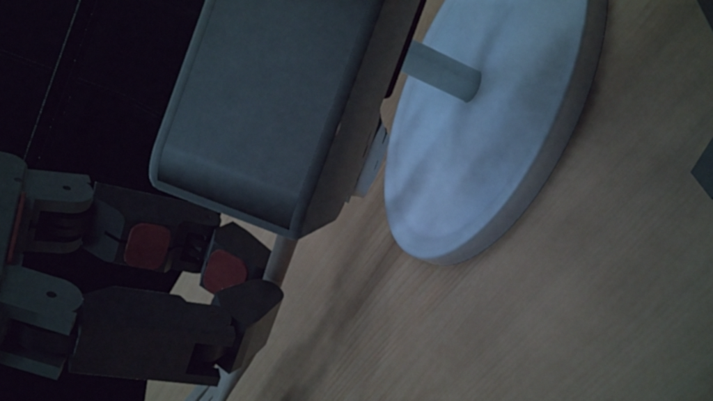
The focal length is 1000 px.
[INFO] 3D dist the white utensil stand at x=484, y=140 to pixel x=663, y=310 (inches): 7.1
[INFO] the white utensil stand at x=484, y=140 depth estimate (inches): 21.3
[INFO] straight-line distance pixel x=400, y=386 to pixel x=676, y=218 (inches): 8.7
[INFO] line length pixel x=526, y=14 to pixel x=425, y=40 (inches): 5.1
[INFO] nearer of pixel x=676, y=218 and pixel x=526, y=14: pixel x=676, y=218
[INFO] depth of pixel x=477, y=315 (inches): 20.1
